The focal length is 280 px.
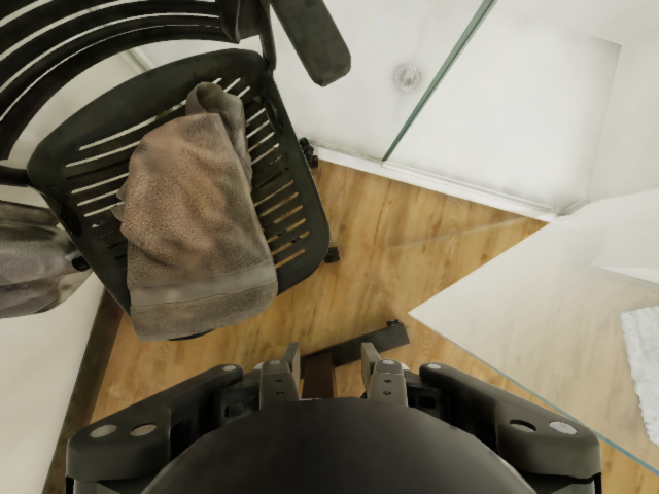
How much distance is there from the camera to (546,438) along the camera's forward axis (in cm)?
6.9

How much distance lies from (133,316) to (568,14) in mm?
1649

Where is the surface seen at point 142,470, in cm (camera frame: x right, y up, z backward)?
(-4.6, -5.5, -6.8)

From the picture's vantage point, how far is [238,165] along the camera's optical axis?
50.7cm

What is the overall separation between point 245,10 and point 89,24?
21.2 centimetres

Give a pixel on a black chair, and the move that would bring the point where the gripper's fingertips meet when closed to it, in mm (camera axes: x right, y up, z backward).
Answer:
(254, 15), offset (-112, 412, -247)

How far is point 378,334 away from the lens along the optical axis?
0.923m

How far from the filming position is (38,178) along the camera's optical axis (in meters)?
0.499

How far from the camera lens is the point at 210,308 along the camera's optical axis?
1.640 ft

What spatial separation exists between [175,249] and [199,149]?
18.0cm

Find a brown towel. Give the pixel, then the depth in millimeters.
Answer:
(209, 255), 511 millimeters

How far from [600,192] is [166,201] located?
1357mm

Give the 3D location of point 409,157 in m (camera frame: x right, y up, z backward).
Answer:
(0.295, 0.329, -1.030)

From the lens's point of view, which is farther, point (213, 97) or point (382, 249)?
point (382, 249)

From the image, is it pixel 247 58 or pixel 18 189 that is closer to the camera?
pixel 247 58

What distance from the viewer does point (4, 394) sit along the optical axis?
649 millimetres

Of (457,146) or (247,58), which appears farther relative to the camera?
(457,146)

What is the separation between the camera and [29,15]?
342mm

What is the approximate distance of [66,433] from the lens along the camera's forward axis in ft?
2.835
